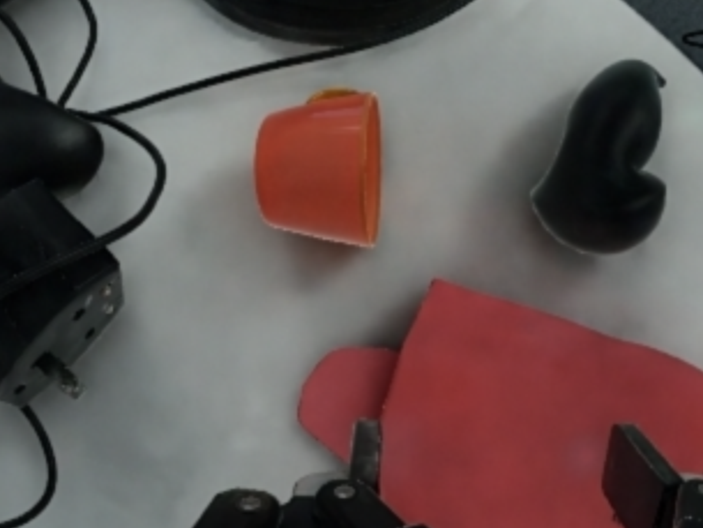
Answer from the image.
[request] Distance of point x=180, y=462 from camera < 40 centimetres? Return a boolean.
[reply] true
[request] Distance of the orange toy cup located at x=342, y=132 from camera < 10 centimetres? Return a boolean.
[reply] false
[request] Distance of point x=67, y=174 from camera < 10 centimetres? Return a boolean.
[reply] false
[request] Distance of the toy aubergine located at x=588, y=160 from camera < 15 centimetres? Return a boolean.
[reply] false
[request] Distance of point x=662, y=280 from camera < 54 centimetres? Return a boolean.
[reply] true
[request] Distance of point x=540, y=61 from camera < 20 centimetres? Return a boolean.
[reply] false
